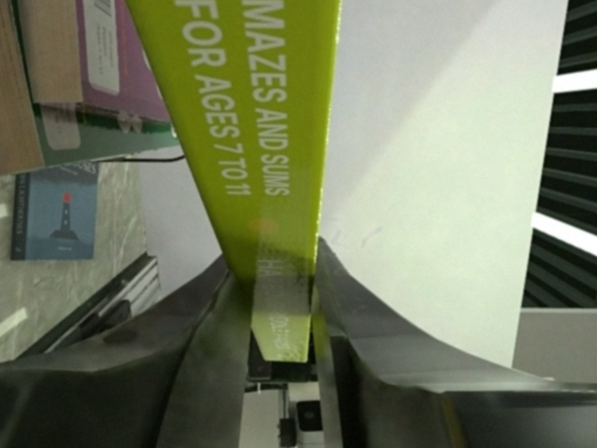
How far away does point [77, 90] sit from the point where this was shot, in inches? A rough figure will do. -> 6
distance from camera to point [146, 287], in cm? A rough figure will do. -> 86
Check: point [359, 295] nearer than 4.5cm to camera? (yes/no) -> No
